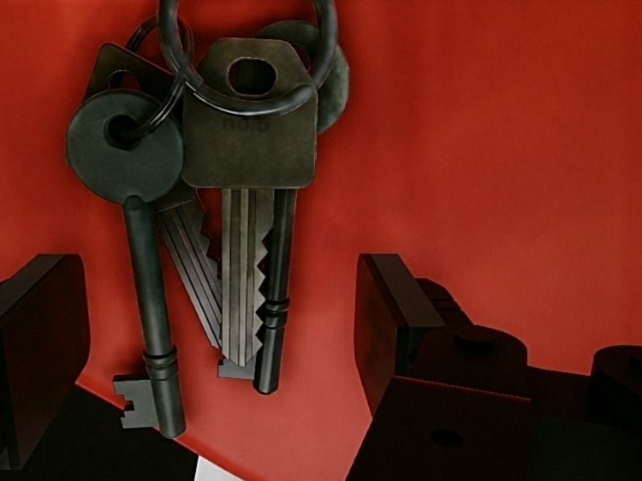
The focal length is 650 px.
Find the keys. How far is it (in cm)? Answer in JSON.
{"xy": [107, 151], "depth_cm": 11.5}
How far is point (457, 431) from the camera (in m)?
0.052
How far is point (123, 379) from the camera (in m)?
0.138
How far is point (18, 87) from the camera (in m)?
0.125
